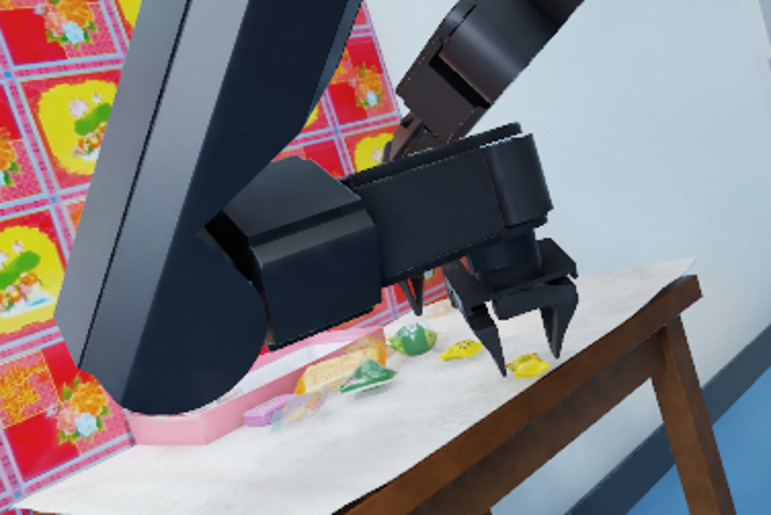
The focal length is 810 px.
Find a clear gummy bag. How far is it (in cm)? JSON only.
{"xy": [298, 413], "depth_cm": 81.5}
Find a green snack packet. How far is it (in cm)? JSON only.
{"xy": [359, 382], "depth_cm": 84.0}
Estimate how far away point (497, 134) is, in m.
0.570
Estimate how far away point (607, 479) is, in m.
1.637
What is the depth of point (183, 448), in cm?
88.4
